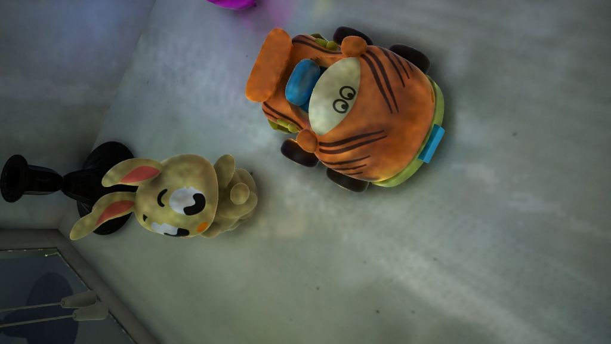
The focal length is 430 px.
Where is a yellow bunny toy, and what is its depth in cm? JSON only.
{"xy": [194, 198], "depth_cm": 26.7}
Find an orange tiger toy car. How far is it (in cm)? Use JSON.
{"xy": [338, 108], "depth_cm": 24.5}
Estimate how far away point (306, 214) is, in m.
0.321
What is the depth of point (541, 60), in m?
0.253
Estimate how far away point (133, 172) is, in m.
0.244
